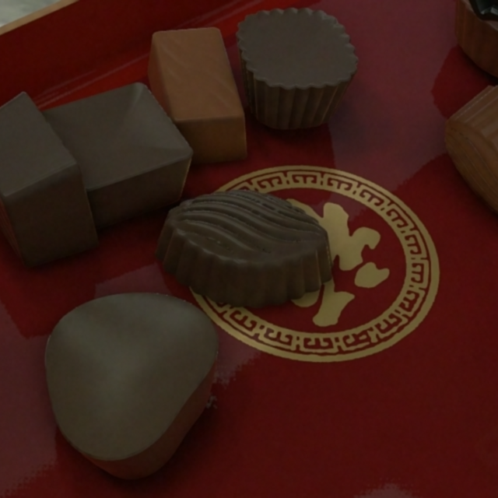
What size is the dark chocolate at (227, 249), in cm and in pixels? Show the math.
True span ≈ 3.7 cm
Endpoints: (156, 249), (330, 249)
Span in pixels = 330 - 156 = 174 px
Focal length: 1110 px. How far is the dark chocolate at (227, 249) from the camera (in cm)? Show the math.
Depth = focal length * true span / span in pixels = 1110 * 3.7 / 174 = 23.6 cm
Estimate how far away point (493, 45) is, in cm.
27.3
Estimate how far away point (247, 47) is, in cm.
25.6
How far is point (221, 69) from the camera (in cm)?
26.1
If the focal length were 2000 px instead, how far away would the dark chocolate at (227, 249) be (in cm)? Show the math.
Depth = focal length * true span / span in pixels = 2000 * 3.7 / 174 = 42.5 cm
